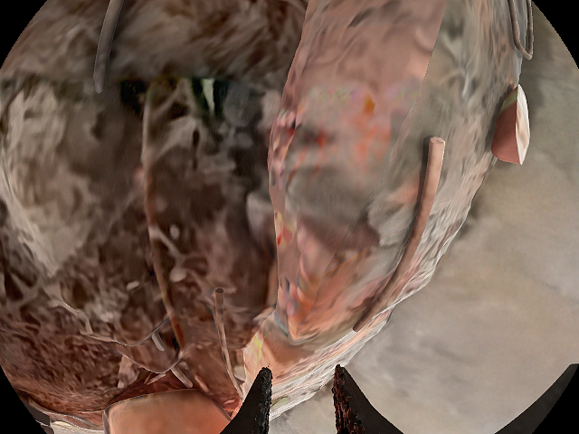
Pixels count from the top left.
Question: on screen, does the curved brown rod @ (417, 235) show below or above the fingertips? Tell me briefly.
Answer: In the image, the curved brown rod @ (417, 235) is above the fingertips.

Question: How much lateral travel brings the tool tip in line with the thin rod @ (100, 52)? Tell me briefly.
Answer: Roughly 10.9 cm to the left for the thin rod @ (100, 52).

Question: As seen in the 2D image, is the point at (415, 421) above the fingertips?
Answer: No.

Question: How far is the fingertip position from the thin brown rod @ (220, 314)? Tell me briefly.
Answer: About 7.7 cm.

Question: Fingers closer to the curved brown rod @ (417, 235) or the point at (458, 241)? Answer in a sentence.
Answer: The curved brown rod @ (417, 235), it's closer.

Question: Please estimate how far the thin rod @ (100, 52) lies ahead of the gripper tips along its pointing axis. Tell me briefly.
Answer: 3.3 cm forward.

